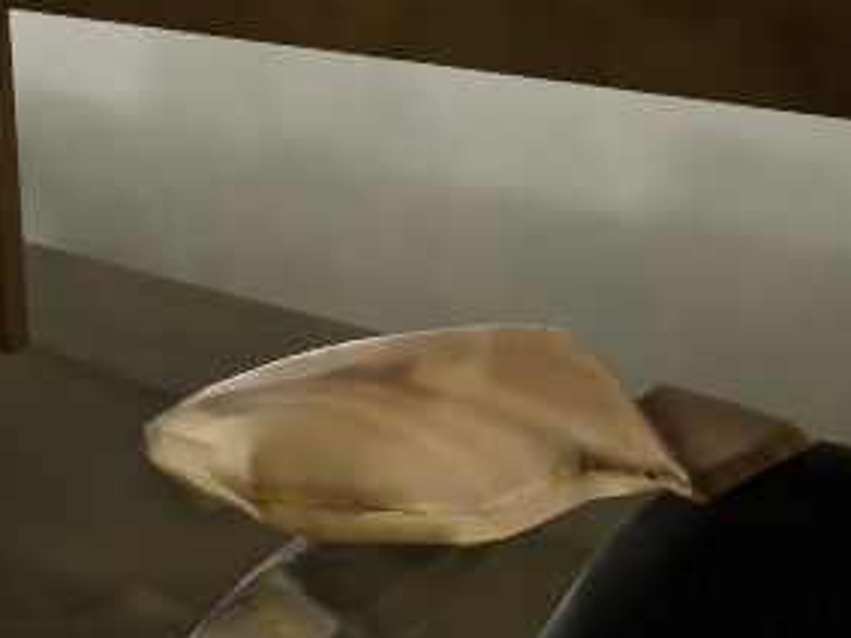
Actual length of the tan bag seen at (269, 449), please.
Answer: around 13.0 cm
